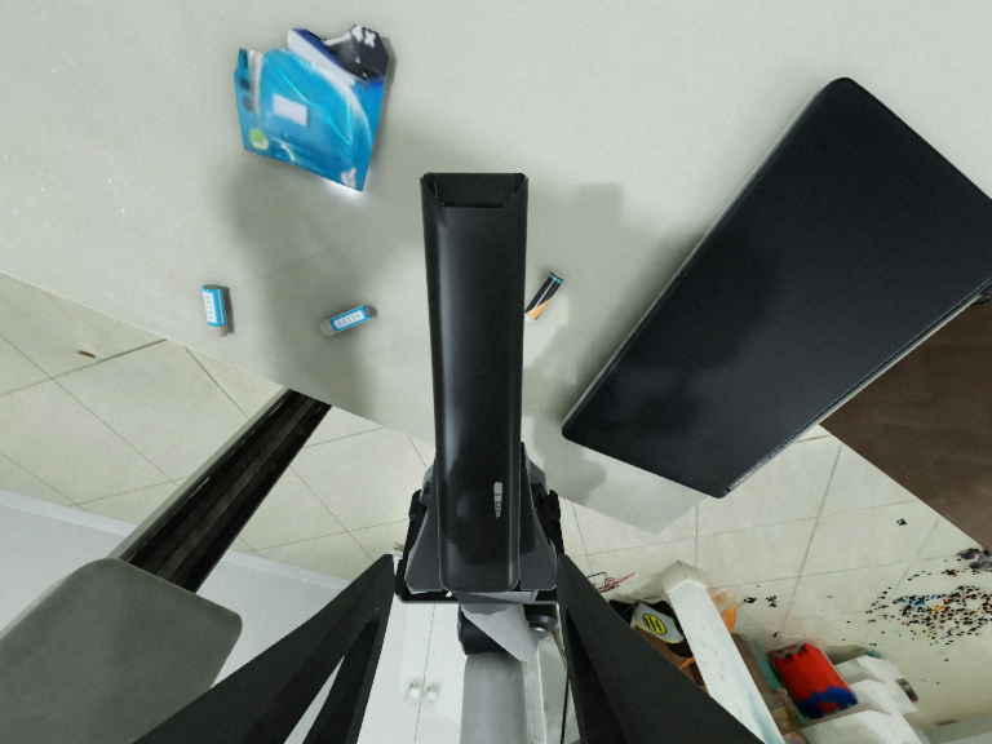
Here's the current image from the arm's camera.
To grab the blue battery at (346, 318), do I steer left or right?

Left

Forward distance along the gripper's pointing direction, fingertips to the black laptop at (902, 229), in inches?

Roughly 7.1 inches

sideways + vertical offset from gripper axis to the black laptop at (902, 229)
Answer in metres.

Right 0.320 metres, then up 0.135 metres

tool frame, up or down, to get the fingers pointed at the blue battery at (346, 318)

Up

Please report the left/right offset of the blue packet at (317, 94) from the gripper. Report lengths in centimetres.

Left 11.5 centimetres

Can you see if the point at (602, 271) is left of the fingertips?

No

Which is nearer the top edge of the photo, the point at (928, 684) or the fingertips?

The fingertips

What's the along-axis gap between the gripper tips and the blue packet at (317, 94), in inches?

Roughly 6.8 inches

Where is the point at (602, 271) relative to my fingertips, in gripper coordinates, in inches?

Right 4.1 inches, then up 4.1 inches, then forward 8.6 inches

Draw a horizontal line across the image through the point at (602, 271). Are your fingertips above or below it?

Below

